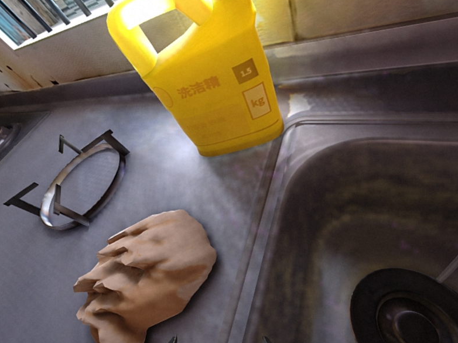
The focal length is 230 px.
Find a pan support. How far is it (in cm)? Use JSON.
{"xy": [91, 212], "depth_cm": 38.5}
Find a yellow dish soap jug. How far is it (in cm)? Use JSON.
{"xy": [208, 88], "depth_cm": 26.6}
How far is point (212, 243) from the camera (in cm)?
27.6
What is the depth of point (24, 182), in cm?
56.4
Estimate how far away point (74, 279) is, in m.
0.326
